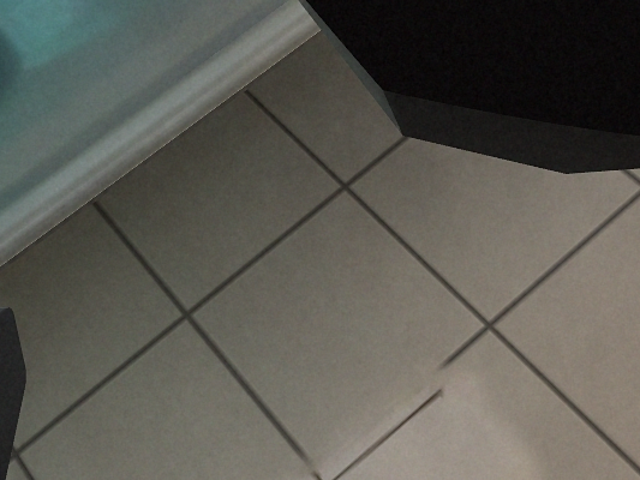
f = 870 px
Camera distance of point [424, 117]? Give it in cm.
1.9 cm.
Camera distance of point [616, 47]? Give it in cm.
2.2 cm.
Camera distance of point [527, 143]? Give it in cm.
1.9 cm.
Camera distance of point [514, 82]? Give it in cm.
2.2 cm.
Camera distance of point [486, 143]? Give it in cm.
2.0 cm.
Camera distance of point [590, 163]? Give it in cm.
2.0 cm.
